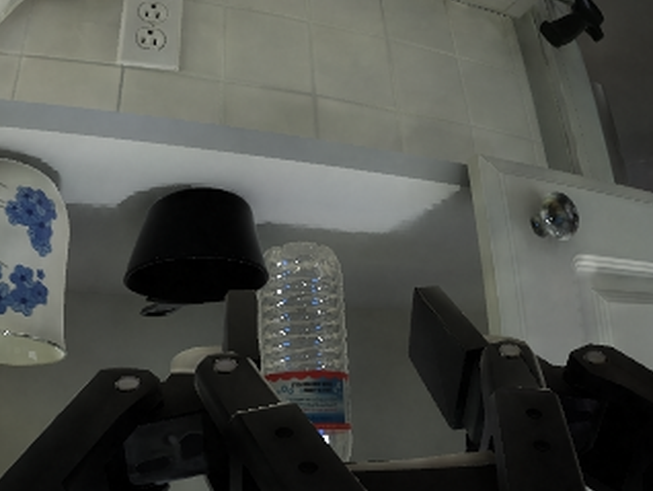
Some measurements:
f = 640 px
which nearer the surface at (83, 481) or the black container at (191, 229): the surface at (83, 481)
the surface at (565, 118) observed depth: 89.7 centimeters
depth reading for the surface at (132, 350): 54.5 centimeters
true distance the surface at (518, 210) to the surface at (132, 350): 35.5 centimeters
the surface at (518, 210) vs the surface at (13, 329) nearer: the surface at (13, 329)
